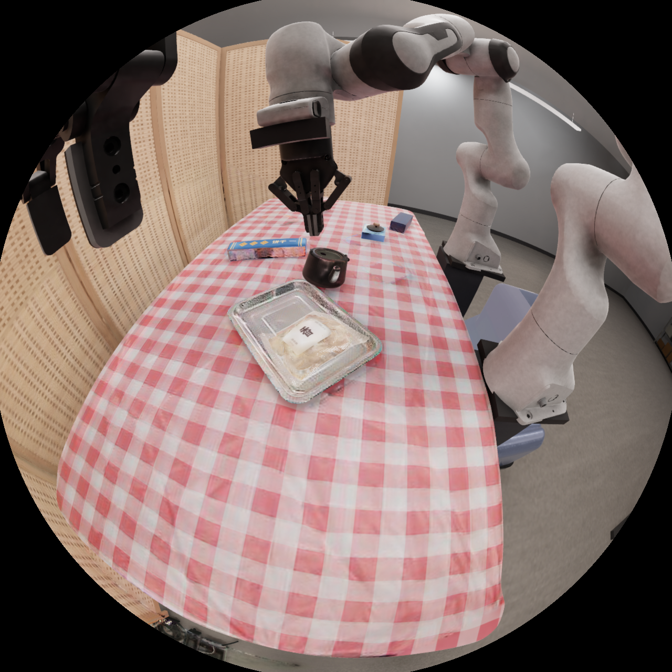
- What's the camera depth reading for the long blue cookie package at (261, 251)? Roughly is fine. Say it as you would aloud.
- fifty-seven centimetres
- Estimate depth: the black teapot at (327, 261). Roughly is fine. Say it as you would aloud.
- forty-five centimetres
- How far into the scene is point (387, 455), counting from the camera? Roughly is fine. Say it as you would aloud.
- twenty-seven centimetres
